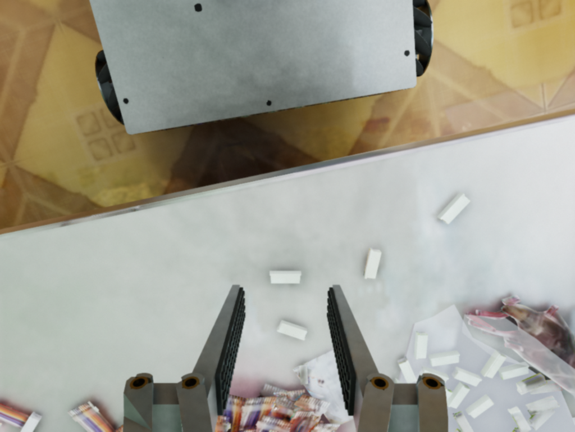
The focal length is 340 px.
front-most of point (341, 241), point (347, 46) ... point (341, 241)
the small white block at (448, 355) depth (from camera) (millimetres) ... 265
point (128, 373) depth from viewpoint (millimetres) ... 271
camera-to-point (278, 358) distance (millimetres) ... 269
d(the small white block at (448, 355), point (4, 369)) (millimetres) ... 346
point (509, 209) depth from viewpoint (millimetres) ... 238
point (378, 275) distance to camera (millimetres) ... 251
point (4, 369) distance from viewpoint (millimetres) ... 269
